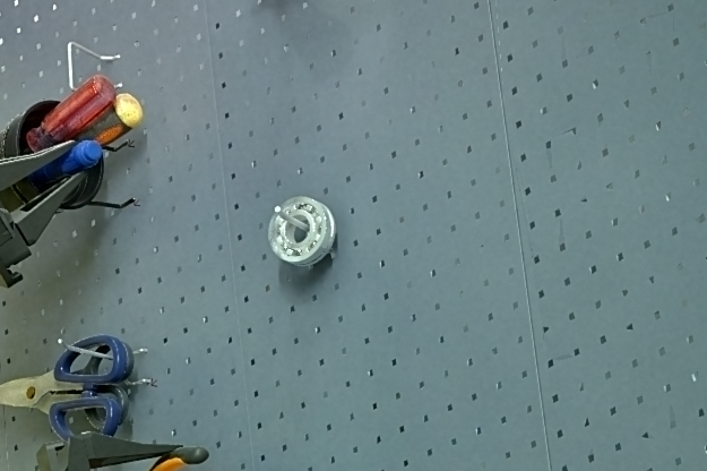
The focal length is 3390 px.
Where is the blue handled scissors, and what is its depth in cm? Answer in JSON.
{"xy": [25, 394], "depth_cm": 259.4}
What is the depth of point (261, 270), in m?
2.449
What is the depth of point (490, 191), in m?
2.273
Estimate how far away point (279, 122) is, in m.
2.454
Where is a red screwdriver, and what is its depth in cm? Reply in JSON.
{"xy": [88, 92], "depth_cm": 251.6}
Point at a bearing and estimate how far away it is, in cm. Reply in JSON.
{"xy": [327, 228], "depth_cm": 236.7}
